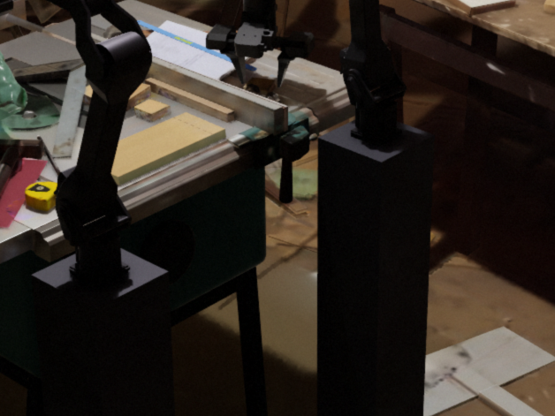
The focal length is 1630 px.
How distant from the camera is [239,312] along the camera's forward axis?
3095 mm

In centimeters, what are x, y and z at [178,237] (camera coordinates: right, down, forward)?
(-16.9, 5.0, 277.3)

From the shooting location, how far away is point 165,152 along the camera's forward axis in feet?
8.73

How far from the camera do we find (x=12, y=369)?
2761mm

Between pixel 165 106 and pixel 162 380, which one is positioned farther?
pixel 165 106

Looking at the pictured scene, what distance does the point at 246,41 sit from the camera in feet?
9.18

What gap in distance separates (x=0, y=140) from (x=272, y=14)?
0.53 m

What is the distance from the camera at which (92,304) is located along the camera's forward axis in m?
2.28

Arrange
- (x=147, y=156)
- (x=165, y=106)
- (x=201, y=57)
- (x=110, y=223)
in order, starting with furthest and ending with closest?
(x=201, y=57), (x=165, y=106), (x=147, y=156), (x=110, y=223)

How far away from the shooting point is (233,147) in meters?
2.72

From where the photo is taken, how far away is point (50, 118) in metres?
2.81

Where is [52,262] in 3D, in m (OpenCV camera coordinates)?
(-0.360, 0.088, 2.605)

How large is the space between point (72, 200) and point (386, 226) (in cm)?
65.9

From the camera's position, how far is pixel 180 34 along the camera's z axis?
10.142 feet

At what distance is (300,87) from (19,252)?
2.270 feet

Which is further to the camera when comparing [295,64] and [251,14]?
[295,64]

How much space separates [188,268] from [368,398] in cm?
39.6
